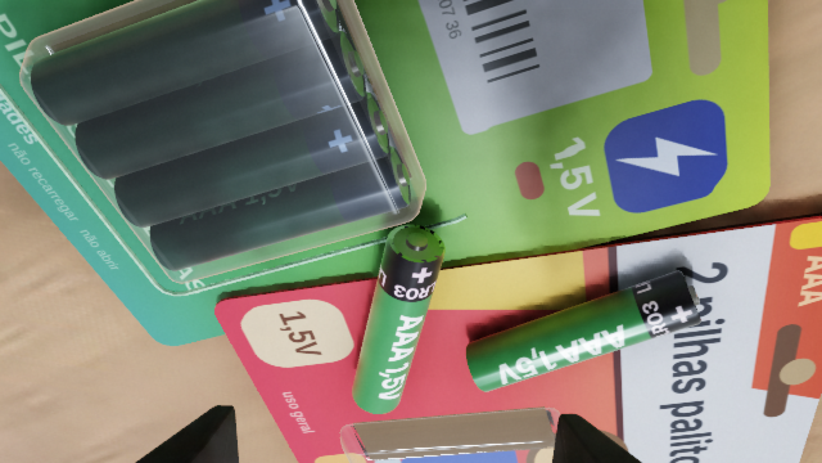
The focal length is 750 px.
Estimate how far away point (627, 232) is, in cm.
13.6
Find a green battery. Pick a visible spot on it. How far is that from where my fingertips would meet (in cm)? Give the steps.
Where the fingertips would meet: pixel (396, 442), depth ≈ 11.6 cm
Green battery: pixel (407, 306), depth ≈ 13.1 cm
Ahead = object depth − fingertip depth = 13.1 − 11.6 = 1.5 cm
Right of the fingertips ≈ 0.2 cm
Down from the fingertips ≈ -1.9 cm
Total distance = √(ahead² + right² + down²) = √(1.5² + 0.2² + (-1.9)²) = 2.4 cm
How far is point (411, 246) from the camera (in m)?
0.13
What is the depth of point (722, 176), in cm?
12.8
